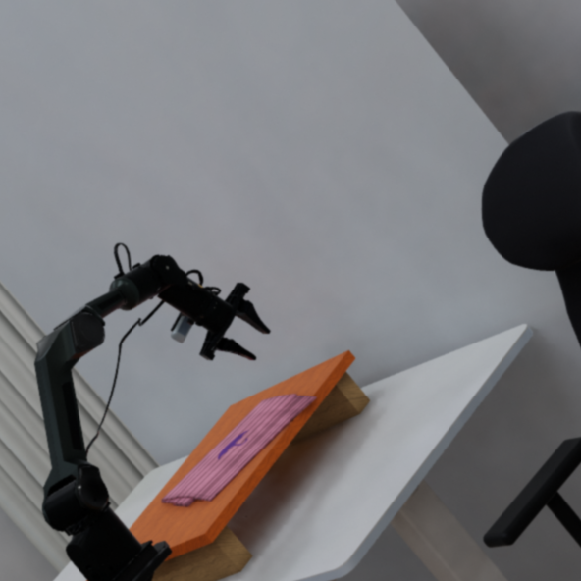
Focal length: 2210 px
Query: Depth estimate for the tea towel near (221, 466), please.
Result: 3.85 m
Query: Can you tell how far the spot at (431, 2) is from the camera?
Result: 3.71 m
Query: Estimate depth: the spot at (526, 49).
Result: 3.65 m
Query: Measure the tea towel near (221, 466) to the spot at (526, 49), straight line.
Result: 0.89 m
